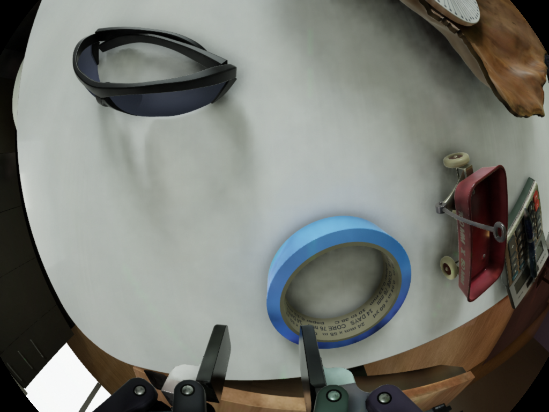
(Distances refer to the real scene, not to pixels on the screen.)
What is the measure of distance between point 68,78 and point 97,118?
0.070 meters

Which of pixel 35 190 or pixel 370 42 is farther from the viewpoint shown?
pixel 35 190

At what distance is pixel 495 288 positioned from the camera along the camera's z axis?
157 millimetres

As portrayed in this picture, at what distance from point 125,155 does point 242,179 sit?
88 mm

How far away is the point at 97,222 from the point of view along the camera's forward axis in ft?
0.443

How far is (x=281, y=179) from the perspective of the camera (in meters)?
0.128

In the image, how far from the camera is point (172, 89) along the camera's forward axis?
0.085 meters

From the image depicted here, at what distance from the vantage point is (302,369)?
8.2 cm

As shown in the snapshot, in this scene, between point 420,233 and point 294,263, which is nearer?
point 294,263

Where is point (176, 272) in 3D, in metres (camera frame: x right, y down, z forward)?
(-0.073, 0.049, 0.144)

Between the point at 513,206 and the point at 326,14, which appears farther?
the point at 513,206

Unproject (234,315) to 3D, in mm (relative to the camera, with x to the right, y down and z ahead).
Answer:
(-31, 85, 152)

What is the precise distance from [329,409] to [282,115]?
14.1cm

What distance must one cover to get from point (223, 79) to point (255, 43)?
4.1 centimetres

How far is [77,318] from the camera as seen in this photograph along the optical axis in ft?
0.545

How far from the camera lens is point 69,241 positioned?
14.0 centimetres

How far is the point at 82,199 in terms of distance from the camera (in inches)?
5.14
